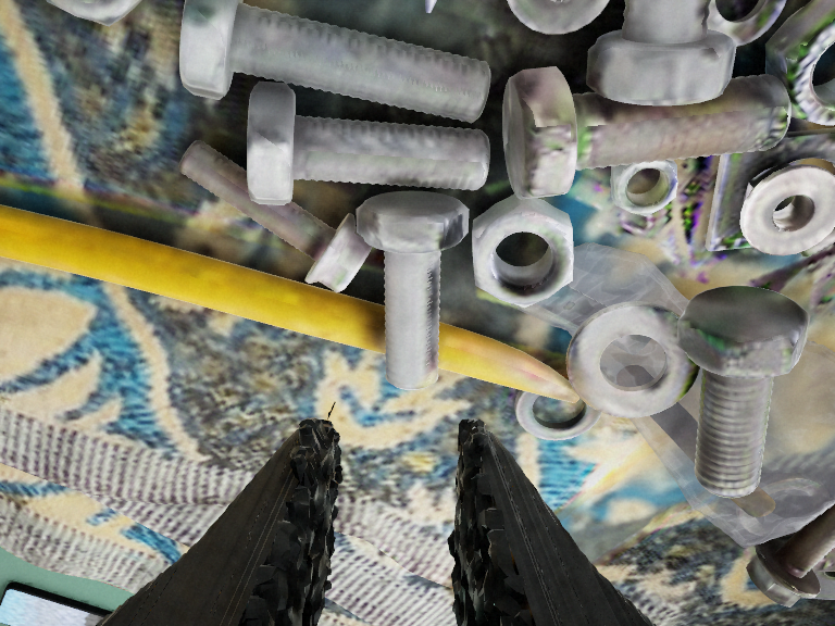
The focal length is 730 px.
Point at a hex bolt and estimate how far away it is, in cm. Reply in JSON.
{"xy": [437, 220], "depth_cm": 11.4}
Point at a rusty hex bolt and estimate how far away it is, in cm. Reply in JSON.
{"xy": [602, 125], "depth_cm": 10.7}
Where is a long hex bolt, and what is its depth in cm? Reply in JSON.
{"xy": [203, 54], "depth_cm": 9.9}
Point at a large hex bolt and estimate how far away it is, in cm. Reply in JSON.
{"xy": [667, 36], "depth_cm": 9.9}
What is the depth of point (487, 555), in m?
0.072
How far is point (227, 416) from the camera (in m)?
0.159
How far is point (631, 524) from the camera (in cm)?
17.7
